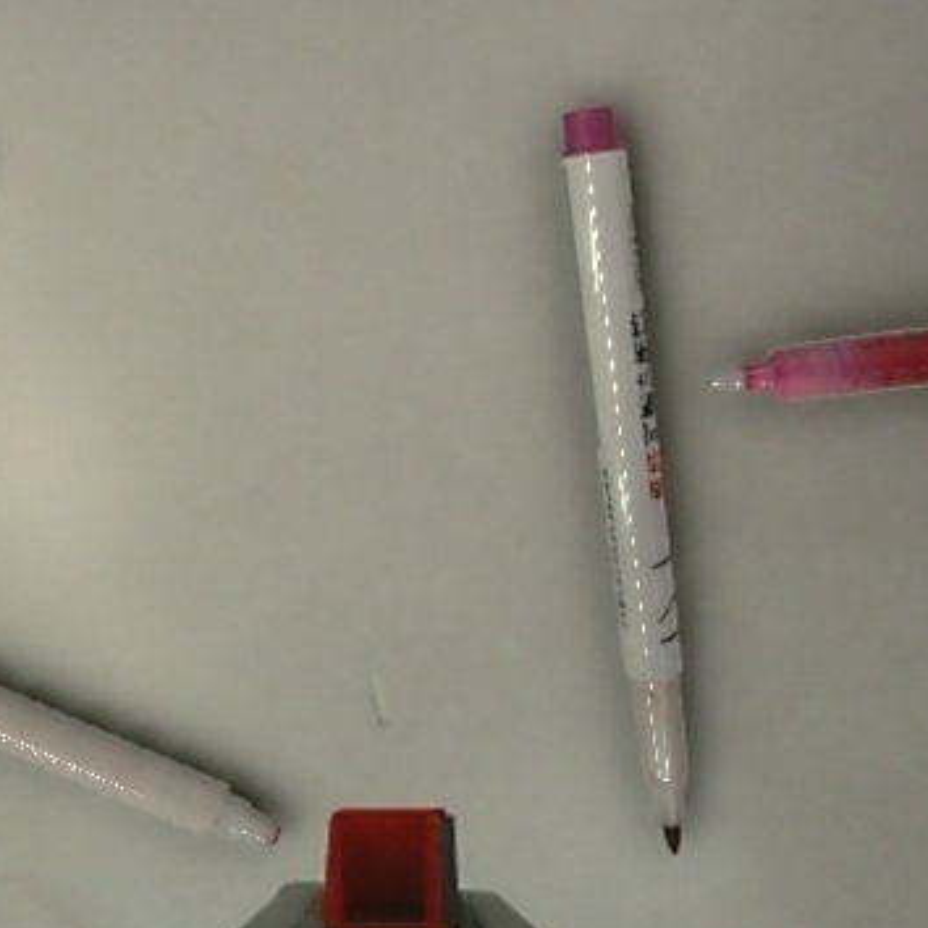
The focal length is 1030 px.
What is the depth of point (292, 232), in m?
0.186
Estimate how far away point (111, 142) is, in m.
0.185
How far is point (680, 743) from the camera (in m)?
0.189
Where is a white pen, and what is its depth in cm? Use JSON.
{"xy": [640, 491], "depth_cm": 18.0}
